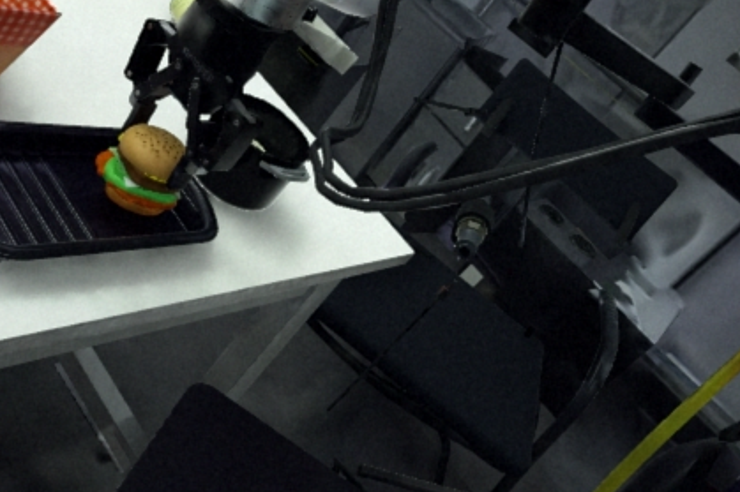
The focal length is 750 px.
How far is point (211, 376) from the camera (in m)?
1.002
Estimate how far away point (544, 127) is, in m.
1.693
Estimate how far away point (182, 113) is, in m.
0.884
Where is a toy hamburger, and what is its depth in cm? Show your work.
Position in the image: (135, 178)
Opposite edges: (134, 211), (144, 123)
Size in pixels = √((144 - 134)² + (211 - 123)²) = 89 px
True size ≈ 7.7 cm
Depth = focal length × true size / size in pixels = 750 × 7.7 / 89 = 64.9 cm
